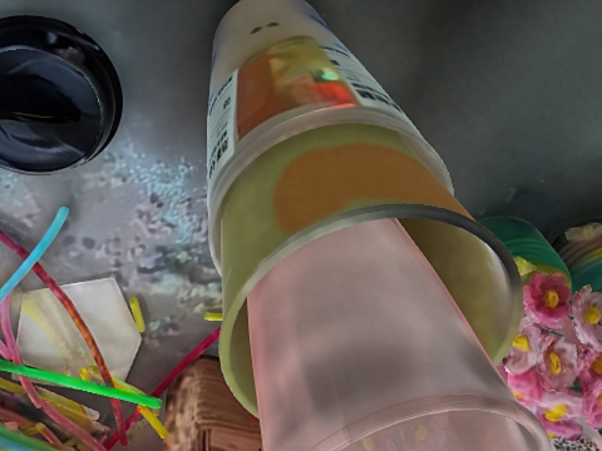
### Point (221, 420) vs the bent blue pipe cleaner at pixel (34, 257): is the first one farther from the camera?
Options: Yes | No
Yes

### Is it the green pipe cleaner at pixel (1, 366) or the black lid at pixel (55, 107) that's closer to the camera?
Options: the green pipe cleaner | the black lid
the black lid

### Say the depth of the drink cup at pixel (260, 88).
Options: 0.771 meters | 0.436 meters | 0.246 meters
0.246 meters

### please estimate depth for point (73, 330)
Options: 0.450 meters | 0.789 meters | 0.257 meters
0.450 meters

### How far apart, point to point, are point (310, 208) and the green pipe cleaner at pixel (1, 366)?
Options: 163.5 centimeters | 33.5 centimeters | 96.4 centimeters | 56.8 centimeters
33.5 centimeters

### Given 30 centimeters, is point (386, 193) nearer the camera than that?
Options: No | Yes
Yes

